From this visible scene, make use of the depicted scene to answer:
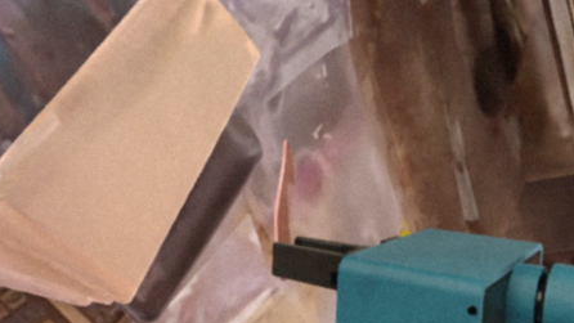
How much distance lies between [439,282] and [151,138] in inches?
9.03

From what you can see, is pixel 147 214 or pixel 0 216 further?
pixel 147 214

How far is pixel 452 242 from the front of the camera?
409mm

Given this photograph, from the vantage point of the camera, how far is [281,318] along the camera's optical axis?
74.7cm

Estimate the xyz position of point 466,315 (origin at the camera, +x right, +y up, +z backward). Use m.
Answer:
(0.091, -0.078, -0.311)

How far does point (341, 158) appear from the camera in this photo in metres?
0.96

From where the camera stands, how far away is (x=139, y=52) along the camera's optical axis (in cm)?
44.4

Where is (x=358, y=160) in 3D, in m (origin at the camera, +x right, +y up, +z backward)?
(0.113, 0.002, -0.988)

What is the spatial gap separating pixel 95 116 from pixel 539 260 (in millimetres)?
312

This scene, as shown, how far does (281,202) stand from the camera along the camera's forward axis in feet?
1.49

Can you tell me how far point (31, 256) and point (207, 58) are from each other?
0.642ft

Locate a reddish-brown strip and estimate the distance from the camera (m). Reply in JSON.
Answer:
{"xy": [279, 216], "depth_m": 0.453}

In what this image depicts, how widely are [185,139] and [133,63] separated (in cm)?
6.7

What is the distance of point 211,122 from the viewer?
1.618 ft

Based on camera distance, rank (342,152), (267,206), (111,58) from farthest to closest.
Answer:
(342,152), (267,206), (111,58)

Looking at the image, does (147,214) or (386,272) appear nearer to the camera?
(386,272)

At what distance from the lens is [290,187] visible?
18.28 inches

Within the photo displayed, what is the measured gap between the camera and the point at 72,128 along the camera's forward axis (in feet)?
1.33
